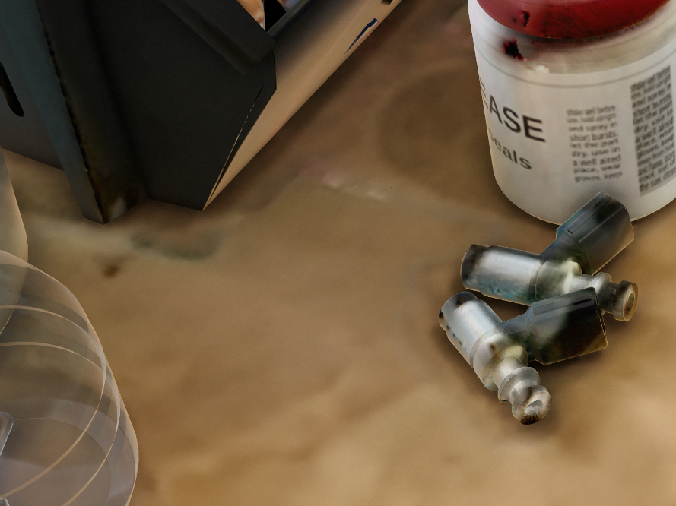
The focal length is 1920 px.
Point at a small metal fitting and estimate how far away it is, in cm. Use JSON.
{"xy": [515, 347], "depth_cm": 43.2}
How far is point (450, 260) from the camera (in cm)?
47.3
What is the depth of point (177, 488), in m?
0.435
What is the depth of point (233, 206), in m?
0.502
